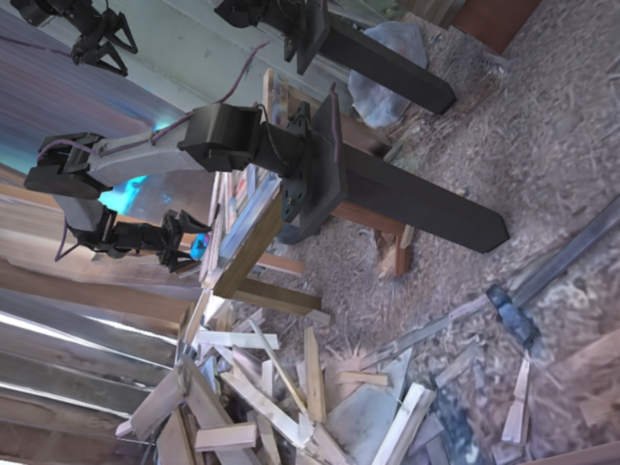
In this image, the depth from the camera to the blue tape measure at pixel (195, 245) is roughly 104 centimetres.
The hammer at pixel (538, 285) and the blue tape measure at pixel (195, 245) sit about 73 centimetres from each other.
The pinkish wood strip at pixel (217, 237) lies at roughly 102 centimetres from the camera.
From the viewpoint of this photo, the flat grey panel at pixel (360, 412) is 89 centimetres away.
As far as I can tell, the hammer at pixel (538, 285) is 67 centimetres from the camera.
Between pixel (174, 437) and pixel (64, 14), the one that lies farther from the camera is pixel (174, 437).
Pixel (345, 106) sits 139 centimetres from the camera.
